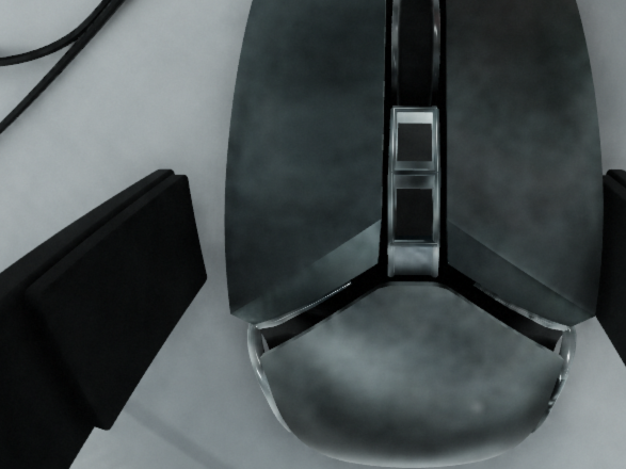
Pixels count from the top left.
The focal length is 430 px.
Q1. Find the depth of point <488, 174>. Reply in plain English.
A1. Roughly 57 mm from the viewpoint.

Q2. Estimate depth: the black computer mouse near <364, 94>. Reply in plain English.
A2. Roughly 60 mm.

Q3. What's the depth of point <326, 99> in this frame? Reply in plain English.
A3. Roughly 63 mm from the viewpoint.

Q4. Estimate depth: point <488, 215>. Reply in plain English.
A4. Around 58 mm.

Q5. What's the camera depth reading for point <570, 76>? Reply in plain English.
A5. 58 mm or so.

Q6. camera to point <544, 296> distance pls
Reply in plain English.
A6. That's 60 mm.

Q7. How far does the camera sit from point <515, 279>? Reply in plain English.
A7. The depth is 60 mm.

